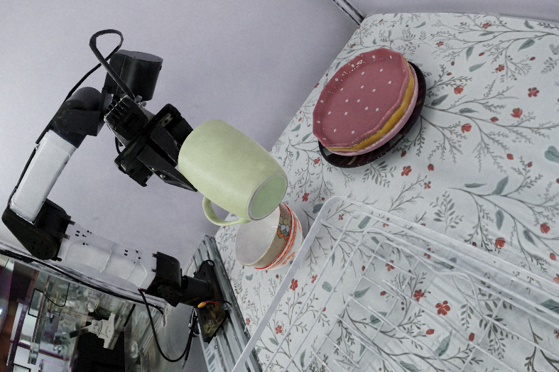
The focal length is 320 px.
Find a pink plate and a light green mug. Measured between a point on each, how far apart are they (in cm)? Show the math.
Pink plate: at (381, 141), depth ≈ 41.0 cm
Light green mug: at (236, 181), depth ≈ 28.9 cm
Gap in the image plane ≈ 20.0 cm
Depth gap = 41.0 - 28.9 = 12.1 cm
Total distance = √(gap in the image plane² + depth gap²) = √(20.0² + 12.1²) = 23.4 cm
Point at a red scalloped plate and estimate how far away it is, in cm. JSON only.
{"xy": [374, 100], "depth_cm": 43.4}
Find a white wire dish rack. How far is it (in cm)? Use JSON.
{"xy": [242, 359], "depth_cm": 35.4}
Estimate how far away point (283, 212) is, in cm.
46.4
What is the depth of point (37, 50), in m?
0.486
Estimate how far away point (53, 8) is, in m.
0.452
